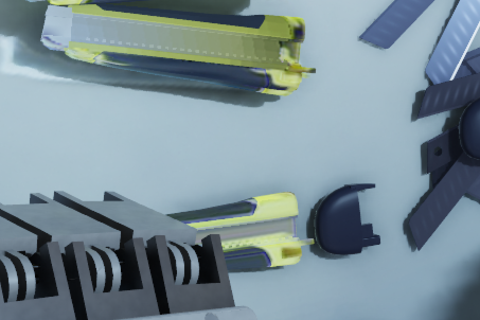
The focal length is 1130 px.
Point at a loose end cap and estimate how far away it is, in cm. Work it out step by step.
Location: (343, 236)
Endpoints: (342, 186), (349, 254)
Span in pixels = √((349 − 342)² + (254 − 186)²) = 68 px
Physical span ≈ 3.7 cm
Distance = focal length × physical span / span in pixels = 1130 × 3.7 / 68 = 61.5 cm
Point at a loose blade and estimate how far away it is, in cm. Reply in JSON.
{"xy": [451, 37], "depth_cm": 63.6}
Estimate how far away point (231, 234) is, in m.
0.590
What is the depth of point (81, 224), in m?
0.387
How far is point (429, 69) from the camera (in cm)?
63.4
